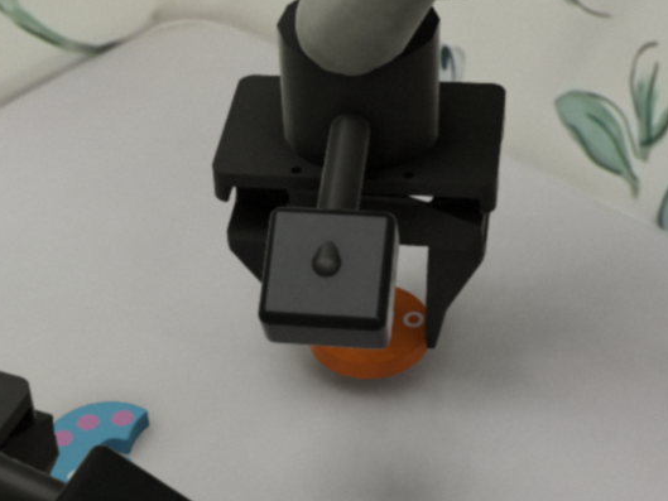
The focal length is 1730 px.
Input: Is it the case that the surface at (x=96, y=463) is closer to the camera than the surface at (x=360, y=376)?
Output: yes
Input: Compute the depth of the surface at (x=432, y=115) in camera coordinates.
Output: around 24.4 in
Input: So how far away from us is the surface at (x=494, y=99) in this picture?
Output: around 25.6 in
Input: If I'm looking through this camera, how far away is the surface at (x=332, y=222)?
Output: around 22.3 in
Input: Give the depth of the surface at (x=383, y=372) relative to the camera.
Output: around 26.9 in
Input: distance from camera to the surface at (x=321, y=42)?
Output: around 22.9 in
